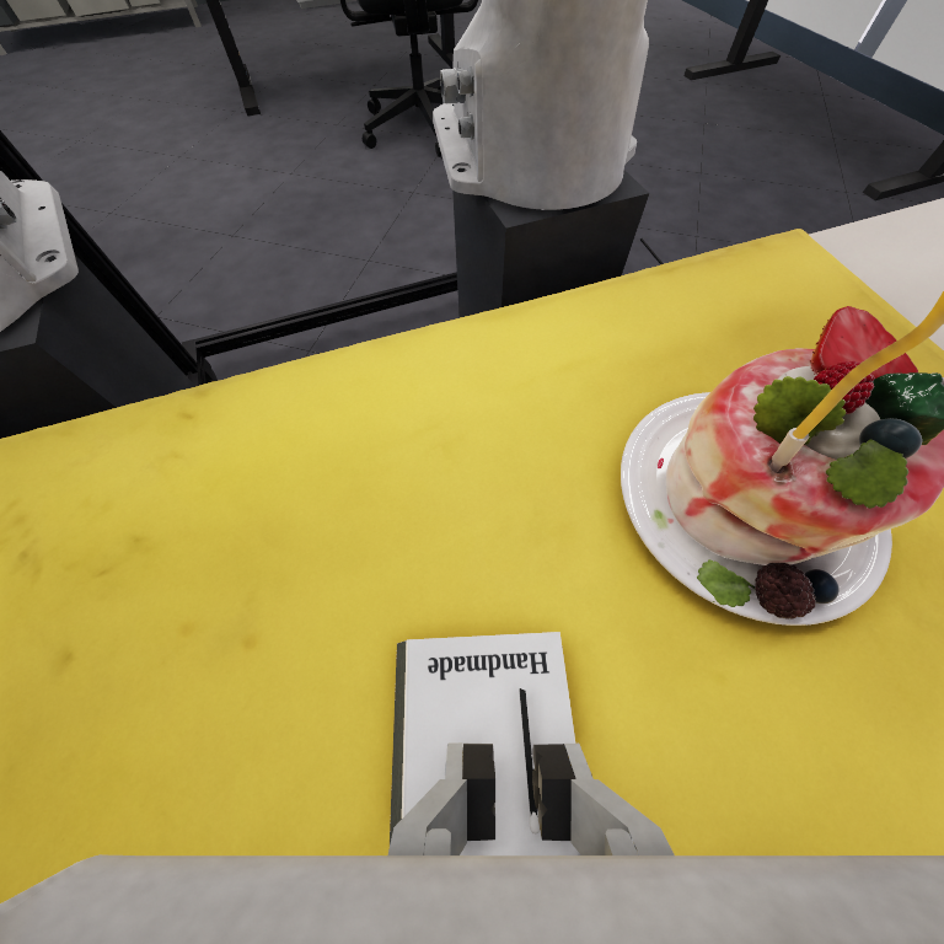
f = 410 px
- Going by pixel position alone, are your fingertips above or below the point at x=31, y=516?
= below
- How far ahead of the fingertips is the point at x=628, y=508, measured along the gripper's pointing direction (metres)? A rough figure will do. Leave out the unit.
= 0.07
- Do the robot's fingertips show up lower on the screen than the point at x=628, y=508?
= yes
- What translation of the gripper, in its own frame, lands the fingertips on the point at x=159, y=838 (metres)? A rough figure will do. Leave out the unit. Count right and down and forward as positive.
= -0.13, 0.04, 0.02
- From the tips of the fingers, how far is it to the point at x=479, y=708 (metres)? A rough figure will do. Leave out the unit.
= 0.03
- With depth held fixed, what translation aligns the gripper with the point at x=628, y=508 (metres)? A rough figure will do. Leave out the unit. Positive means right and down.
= 0.06, -0.07
